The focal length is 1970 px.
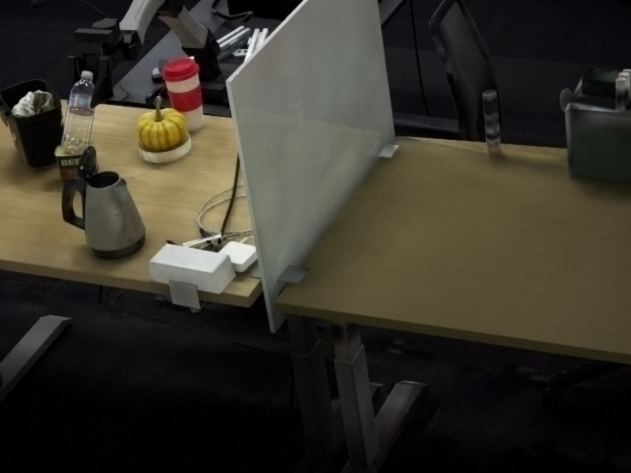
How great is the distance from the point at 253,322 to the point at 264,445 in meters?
0.574

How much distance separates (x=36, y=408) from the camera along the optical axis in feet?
17.945

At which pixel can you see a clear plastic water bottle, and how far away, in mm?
(76, 106), 4631 mm

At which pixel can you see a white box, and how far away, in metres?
[181, 264], 4.479 metres

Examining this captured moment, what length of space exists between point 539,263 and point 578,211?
0.728 feet

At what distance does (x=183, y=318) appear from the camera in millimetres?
5743

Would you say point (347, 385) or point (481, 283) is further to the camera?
point (347, 385)

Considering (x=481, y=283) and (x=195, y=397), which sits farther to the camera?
(x=195, y=397)

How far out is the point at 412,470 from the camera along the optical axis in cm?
503.4

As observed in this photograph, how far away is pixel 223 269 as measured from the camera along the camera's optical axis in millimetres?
4471

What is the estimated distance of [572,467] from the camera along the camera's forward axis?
4.964 meters

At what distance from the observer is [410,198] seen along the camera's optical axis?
4696 millimetres

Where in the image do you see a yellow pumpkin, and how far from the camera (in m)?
(172, 123), 4.975 m

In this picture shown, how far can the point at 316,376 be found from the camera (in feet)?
16.150

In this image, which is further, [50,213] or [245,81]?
[50,213]

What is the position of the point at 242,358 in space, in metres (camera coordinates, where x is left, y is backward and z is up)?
(0.205, -5.540, -0.342)

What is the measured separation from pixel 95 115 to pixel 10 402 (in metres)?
0.867

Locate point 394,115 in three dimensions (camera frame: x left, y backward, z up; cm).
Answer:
(-25.4, -635.0, 38.9)

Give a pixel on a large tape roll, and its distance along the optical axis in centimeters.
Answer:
[156,157], 498.8 centimeters

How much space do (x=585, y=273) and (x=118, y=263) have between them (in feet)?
3.590

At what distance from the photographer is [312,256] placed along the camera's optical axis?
14.903 ft
